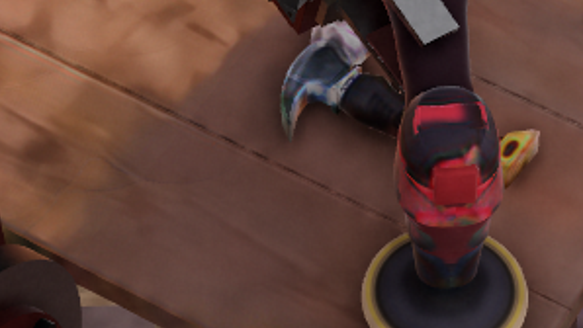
point (51,184) camera range	1.61 m
point (51,184) distance from point (380,127)	0.21 m
depth at point (486,227)	1.44 m
distance between point (198,73) and point (486,227)	0.29 m
depth diff point (104,317) - point (198,73)	0.77 m
measured depth of point (384,120)	1.60 m
measured depth of point (220,84)	1.65 m
